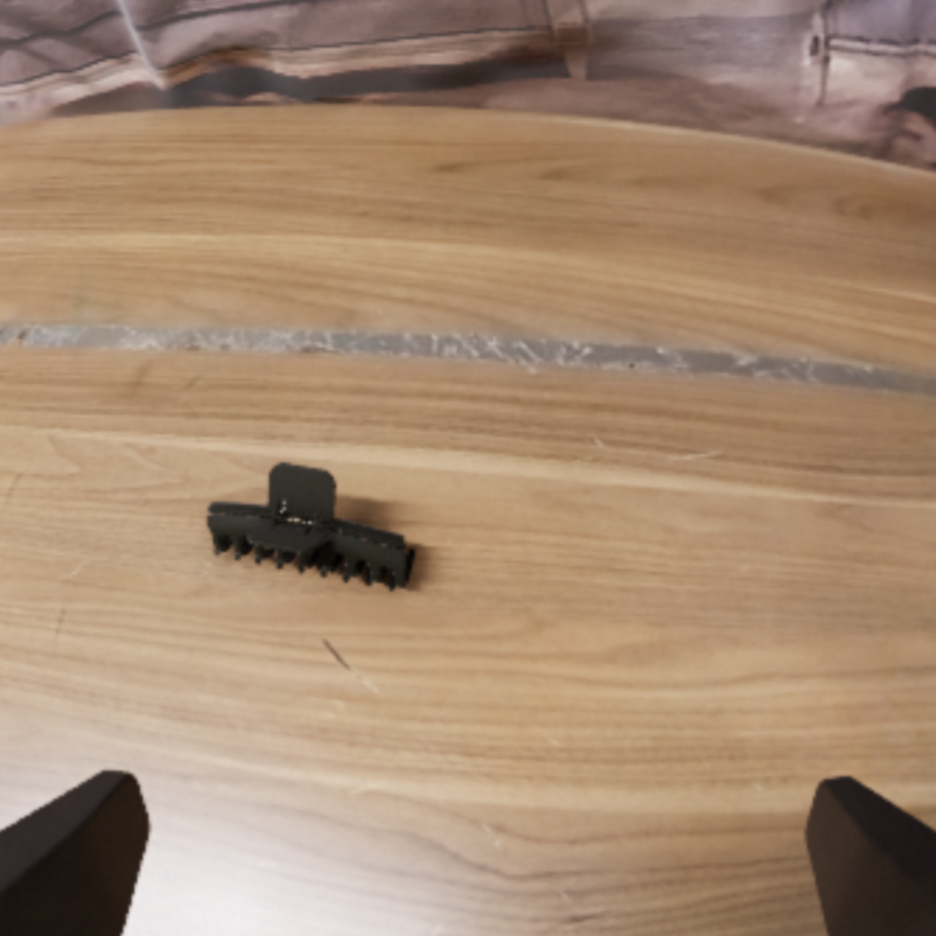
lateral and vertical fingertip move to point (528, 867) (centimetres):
1.6 right, then 20.0 down
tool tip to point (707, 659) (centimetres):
31.0
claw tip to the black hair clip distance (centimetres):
29.6
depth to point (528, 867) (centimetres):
32.0
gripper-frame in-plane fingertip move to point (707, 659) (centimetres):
10.8 right, then 13.4 down
